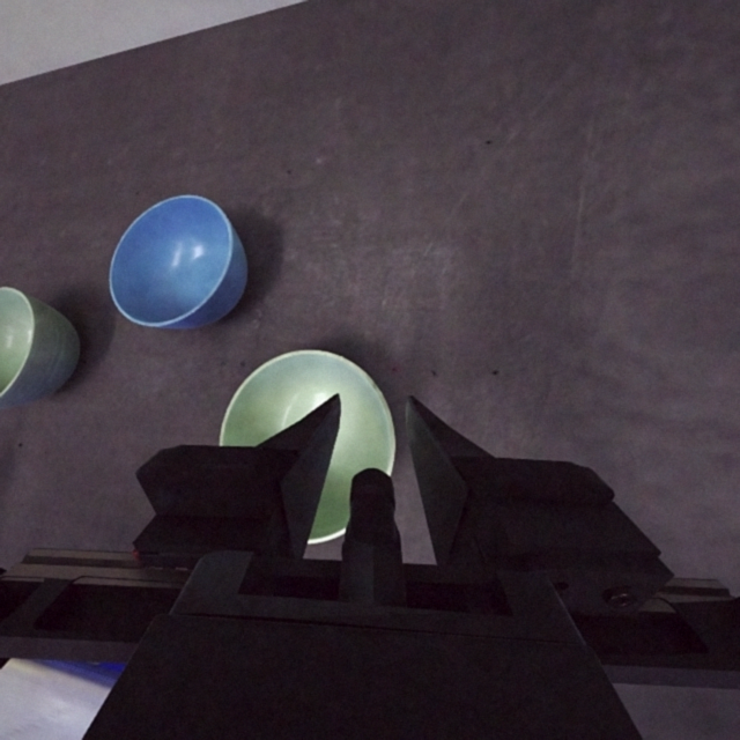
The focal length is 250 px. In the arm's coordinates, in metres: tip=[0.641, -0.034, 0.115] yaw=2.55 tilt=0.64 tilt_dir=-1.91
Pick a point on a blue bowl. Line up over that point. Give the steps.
Blue bowl: pixel (198, 288)
Going straight down, the gripper lands at: (382, 405)
Error right in the image ≈ -0.224 m
Error up in the image ≈ 0.127 m
Image right, in the arm's axes = (cos(yaw), sin(yaw)) = (cos(2.55), sin(2.55)) = (-0.830, 0.558)
Image up, in the arm's axes = (-sin(yaw), cos(yaw)) = (-0.558, -0.830)
Move = error right × image right + error up × image up = -0.224 × (-0.830, 0.558) + 0.127 × (-0.558, -0.830) = (0.115, -0.230) m
Target = tip + move = (0.641, -0.034) + (0.115, -0.230) = (0.756, -0.264) m
Length of the move = √(0.115² + (-0.230)²) = 0.257 m
Already lined up (within 0.02 m)? 0.257 ≥ 0.02, so no
